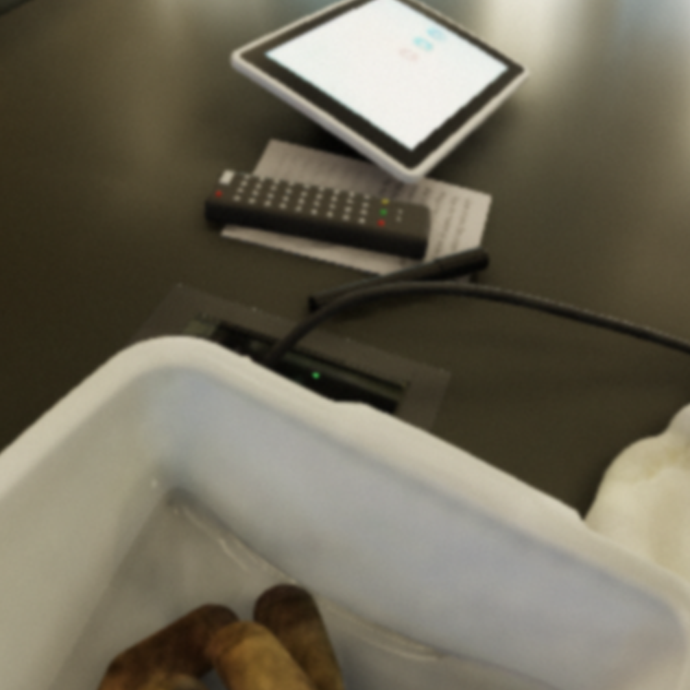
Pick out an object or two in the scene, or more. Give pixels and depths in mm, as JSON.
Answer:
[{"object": "tablet", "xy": [378, 44], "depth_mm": 630}, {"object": "black cable", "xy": [520, 300], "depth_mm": 419}]

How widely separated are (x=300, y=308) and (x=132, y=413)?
192 mm

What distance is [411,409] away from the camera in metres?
0.417

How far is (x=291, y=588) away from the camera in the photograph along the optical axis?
288mm

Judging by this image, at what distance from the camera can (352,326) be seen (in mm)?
462

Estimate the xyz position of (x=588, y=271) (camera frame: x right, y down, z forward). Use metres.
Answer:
(0.184, -0.051, 0.523)

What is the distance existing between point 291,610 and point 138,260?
11.59 inches

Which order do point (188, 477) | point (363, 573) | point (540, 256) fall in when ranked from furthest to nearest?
point (540, 256) → point (188, 477) → point (363, 573)

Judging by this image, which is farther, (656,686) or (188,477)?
(188,477)

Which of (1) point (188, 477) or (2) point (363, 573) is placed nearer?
(2) point (363, 573)

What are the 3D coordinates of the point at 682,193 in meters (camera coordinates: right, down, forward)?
(0.320, -0.131, 0.619)

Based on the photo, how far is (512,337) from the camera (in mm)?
468

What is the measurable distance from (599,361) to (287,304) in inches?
8.28

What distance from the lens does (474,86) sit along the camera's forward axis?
24.92 inches

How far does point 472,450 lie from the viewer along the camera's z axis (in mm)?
402

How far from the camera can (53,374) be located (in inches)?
16.06

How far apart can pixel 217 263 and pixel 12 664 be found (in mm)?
309

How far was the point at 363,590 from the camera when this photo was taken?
0.315 meters
